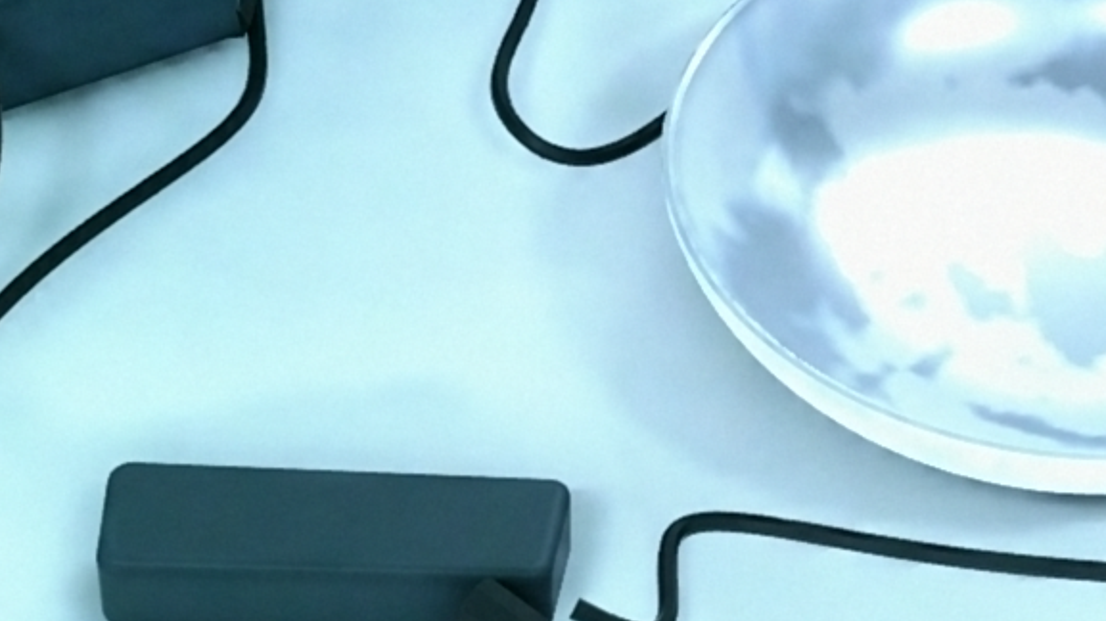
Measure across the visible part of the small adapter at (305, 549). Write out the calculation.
Real size ≈ 7.6 cm
Edge pixels: (97, 543), (569, 558)
Apparent size = √((569 - 97)² + (558 - 543)²) = 472 px
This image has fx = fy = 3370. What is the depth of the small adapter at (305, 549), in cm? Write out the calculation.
Distance = focal length · real size / apparent size = 3370 · 7.6 / 472 = 54.3 cm
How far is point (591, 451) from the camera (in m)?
0.596
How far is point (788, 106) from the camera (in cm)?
64.2
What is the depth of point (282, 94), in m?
0.663
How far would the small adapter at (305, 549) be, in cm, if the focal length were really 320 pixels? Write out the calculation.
Distance = focal length · real size / apparent size = 320 · 7.6 / 472 = 5.2 cm
